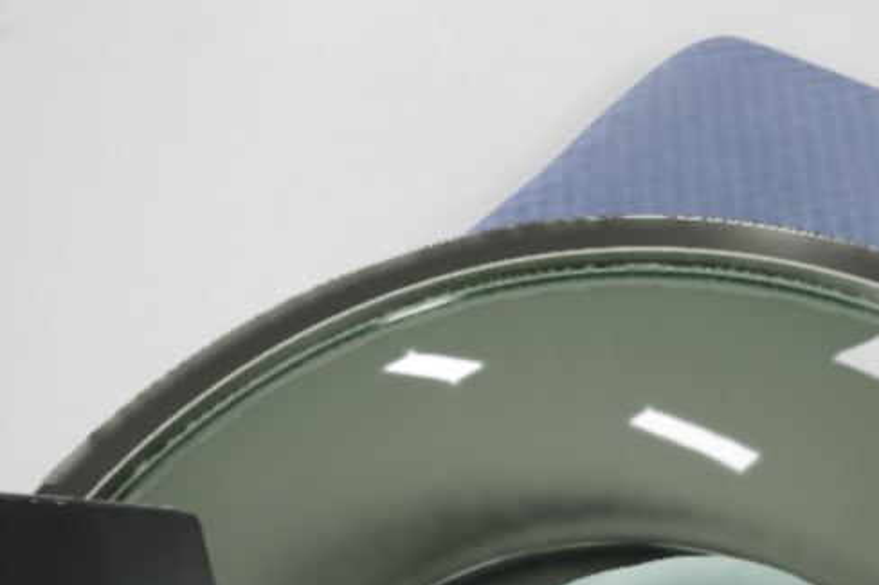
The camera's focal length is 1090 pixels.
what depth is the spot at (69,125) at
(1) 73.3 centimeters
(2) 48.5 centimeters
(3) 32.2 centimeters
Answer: 3
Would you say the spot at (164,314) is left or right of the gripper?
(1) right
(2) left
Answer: 2
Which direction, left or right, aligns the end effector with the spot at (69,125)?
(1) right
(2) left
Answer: 2
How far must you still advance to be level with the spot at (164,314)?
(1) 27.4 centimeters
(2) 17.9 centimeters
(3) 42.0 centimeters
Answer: 2
